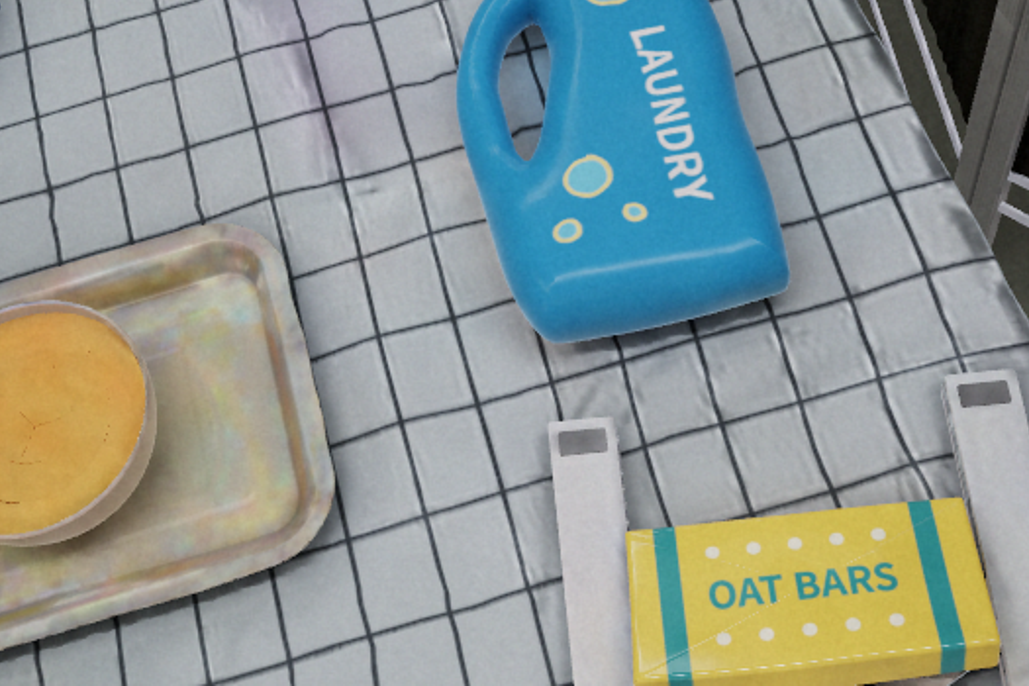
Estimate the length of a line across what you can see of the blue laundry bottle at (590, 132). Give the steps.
Physical span ≈ 13.5 cm
Edge pixels: (470, 168), (736, 89)
Apparent span = √((736 - 470)² + (168 - 89)²) = 277 px
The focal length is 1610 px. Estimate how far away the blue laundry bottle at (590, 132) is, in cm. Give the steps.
Distance from the camera = focal length × physical span / apparent span = 1610 × 13.5 / 277 = 78.5 cm
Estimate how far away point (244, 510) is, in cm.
76.1
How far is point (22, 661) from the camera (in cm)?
74.5
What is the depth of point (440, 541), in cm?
74.6
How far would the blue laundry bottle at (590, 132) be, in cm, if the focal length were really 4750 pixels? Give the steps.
Distance from the camera = focal length × physical span / apparent span = 4750 × 13.5 / 277 = 231.5 cm
